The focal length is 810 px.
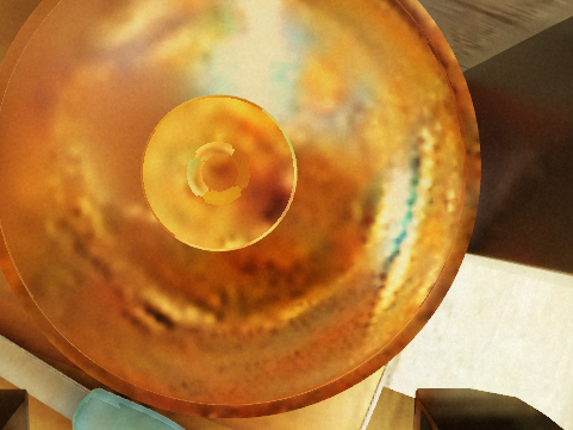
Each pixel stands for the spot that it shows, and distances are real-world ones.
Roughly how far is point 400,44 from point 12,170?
0.065 metres

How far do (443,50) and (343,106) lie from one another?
0.023 metres

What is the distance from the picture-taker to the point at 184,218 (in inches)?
4.39

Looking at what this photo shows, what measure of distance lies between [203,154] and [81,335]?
0.040 metres

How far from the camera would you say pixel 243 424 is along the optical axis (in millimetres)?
213

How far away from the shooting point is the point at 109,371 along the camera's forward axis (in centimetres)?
13.4

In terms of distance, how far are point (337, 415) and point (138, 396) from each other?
88 mm

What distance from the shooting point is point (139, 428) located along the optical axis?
0.203 metres

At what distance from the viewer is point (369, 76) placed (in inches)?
4.87

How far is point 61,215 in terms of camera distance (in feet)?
0.407

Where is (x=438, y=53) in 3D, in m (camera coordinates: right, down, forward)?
(0.025, -0.027, 0.134)

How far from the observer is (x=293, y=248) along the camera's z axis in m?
0.123

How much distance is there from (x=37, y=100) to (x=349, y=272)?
0.183 ft

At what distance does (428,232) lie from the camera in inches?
5.09

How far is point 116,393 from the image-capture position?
212 mm

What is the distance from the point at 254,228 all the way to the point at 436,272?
37mm

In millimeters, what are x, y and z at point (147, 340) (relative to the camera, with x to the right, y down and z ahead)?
(-22, 20, 127)

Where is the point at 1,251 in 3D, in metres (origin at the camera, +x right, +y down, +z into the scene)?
(-0.048, 0.006, 0.135)
